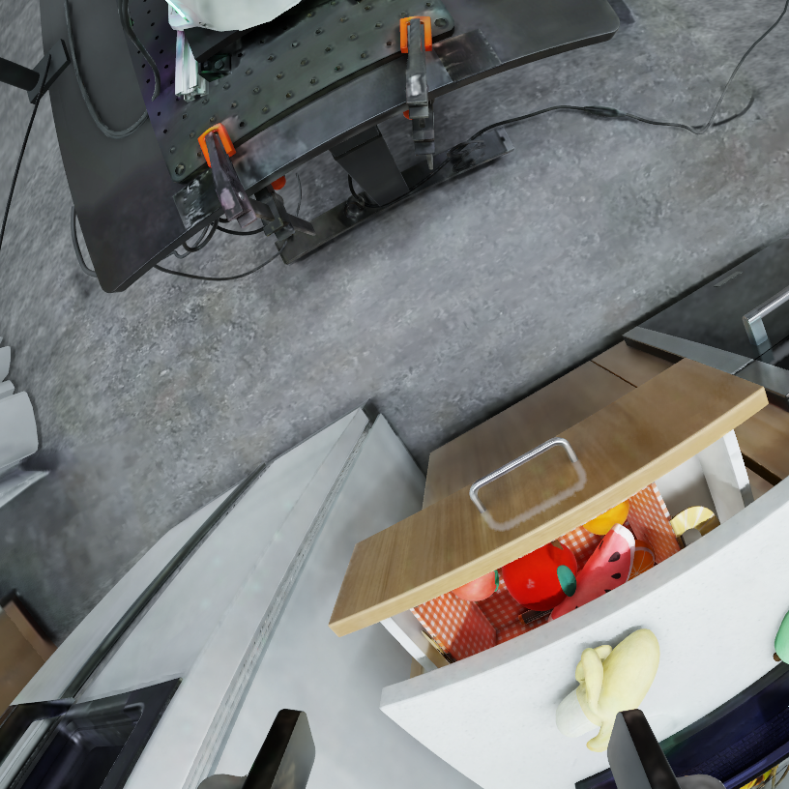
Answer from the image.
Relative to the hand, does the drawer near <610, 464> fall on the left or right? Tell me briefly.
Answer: Right, I think.
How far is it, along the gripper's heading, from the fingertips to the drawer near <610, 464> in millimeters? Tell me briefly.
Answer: About 267 millimeters along the axis.
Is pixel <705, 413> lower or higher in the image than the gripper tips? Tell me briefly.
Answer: Pixel <705, 413> is higher in the image.
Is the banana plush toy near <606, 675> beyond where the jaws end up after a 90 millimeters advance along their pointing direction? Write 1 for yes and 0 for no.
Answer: 1
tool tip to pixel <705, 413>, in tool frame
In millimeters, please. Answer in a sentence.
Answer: The move is 214 millimeters to the right, 52 millimeters up and 249 millimeters forward.
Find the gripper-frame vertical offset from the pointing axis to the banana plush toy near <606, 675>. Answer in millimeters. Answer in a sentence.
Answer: In the gripper frame, the vertical correction needed to align with the banana plush toy near <606, 675> is 162 millimeters down.
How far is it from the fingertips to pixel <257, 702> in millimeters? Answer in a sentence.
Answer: I'd put it at 337 millimeters.
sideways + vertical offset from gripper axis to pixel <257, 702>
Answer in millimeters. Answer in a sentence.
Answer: The in-plane displacement from the gripper axis to pixel <257, 702> amounts to 186 millimeters to the left and 210 millimeters down.
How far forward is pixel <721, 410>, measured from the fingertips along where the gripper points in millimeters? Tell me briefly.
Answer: 237 millimeters in the pointing direction.
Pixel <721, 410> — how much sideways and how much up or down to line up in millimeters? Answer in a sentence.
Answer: Shift it 223 millimeters to the right and 56 millimeters up.
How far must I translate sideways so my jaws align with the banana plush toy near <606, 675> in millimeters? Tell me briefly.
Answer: Probably 123 millimeters to the right.
